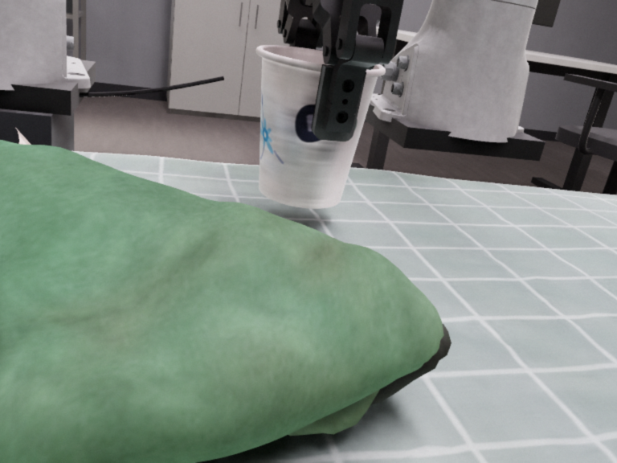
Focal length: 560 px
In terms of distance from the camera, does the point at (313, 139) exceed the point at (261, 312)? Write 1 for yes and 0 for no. 1
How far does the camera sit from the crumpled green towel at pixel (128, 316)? 15.0 cm
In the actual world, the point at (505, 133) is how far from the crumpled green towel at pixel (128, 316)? 55.7 cm
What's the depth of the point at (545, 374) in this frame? 23.3 cm
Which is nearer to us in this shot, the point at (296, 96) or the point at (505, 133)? the point at (296, 96)
